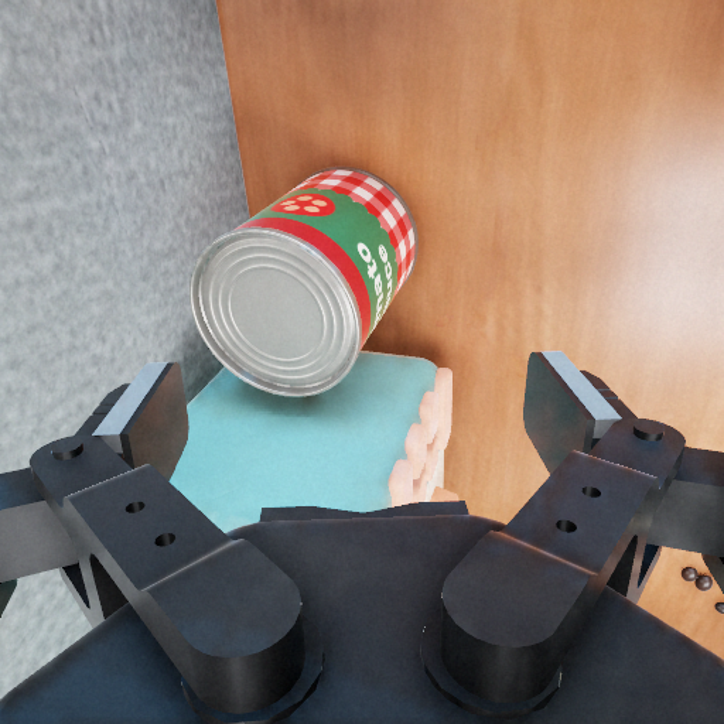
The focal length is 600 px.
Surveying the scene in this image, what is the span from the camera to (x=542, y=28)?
0.213 meters

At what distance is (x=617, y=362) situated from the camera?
0.883ft

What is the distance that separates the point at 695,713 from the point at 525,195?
21.5 cm

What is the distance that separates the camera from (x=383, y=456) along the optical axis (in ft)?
0.724

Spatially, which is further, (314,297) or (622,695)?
(314,297)

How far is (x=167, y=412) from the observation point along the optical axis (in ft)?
0.440

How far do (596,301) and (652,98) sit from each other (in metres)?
0.082

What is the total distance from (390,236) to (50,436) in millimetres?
142

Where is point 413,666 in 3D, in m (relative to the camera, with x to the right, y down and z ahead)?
(0.005, 0.032, 0.063)

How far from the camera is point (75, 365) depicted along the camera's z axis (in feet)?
0.655

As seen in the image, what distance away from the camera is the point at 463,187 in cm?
25.1

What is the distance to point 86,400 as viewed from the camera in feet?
0.678

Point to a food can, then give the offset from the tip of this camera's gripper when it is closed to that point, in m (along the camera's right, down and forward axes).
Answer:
[337,270], offset (-0.007, -0.035, 0.041)

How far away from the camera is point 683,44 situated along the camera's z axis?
0.664 ft

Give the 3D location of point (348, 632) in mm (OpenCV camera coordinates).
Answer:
(-2, 31, 68)

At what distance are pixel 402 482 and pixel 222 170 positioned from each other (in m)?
0.161

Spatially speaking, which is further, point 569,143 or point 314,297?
point 569,143

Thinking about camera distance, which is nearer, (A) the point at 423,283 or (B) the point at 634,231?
(B) the point at 634,231
